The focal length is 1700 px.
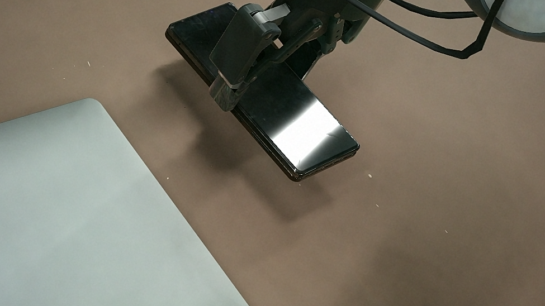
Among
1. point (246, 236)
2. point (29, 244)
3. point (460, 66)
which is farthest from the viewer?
point (460, 66)

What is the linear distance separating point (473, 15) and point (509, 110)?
0.918 feet

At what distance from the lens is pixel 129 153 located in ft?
3.968

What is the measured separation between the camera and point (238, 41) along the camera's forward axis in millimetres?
1165

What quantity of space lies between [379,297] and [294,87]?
6.66 inches

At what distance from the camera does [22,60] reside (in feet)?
4.074

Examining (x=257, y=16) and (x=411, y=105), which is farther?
(x=411, y=105)

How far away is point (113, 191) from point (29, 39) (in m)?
0.154

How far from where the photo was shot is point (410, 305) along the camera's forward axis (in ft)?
4.122

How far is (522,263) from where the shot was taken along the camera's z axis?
1341mm

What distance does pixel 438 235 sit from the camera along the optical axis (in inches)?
51.91

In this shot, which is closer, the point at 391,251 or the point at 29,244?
the point at 29,244

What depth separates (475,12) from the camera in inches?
40.66

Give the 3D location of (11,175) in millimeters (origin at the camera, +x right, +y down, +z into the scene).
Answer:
(-176, 15, 1146)

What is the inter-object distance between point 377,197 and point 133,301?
26.6 centimetres

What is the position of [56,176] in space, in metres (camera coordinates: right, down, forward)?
(-0.148, 0.016, 1.163)

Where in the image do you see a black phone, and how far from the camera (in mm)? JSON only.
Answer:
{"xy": [270, 96], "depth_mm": 1256}

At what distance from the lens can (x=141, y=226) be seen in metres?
1.167
